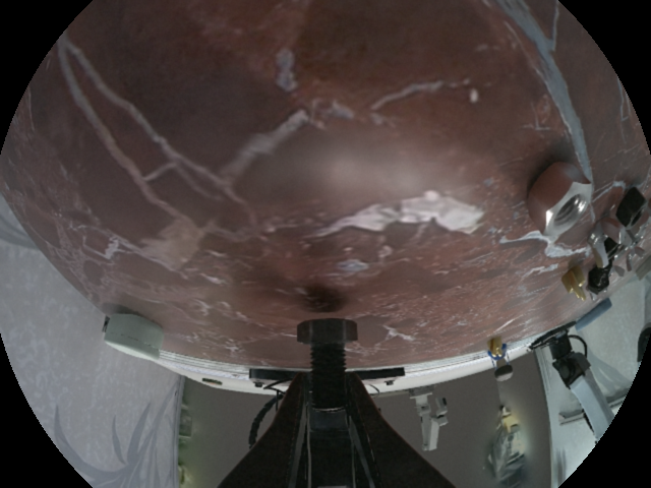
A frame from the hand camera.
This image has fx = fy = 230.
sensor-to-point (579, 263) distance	9.8 cm
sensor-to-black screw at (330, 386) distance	8.1 cm
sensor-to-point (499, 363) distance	25.6 cm
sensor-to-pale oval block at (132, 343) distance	11.2 cm
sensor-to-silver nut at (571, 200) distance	4.7 cm
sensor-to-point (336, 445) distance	18.7 cm
